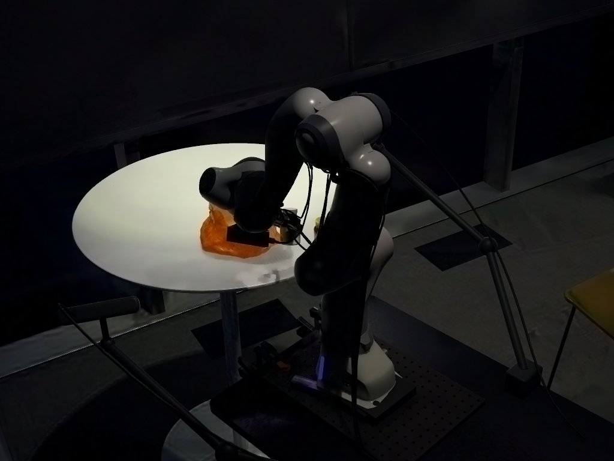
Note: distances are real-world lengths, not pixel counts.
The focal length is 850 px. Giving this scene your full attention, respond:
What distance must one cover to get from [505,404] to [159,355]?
202.2 cm

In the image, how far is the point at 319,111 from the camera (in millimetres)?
1693

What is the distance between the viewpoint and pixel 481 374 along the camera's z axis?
2105 millimetres

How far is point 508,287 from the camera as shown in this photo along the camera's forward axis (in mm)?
4000

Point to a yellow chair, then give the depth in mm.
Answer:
[601,301], 2718 mm

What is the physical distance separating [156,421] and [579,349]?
178.4 cm

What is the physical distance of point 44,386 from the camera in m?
3.558

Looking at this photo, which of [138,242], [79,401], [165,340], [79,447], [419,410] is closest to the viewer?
[419,410]

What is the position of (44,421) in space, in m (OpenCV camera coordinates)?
(-1.043, 0.757, 3.389)

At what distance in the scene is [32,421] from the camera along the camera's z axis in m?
3.392

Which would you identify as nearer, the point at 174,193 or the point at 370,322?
the point at 370,322

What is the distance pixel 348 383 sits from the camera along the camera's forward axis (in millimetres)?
2017

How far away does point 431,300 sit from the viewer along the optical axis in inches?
155.25

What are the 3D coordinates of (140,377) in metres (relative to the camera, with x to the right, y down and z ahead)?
(-0.348, 0.305, 1.776)

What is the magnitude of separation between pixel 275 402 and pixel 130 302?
1.604 feet

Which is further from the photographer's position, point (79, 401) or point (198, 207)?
point (79, 401)

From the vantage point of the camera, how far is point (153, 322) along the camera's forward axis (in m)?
3.878

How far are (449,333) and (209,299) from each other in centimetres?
112.3
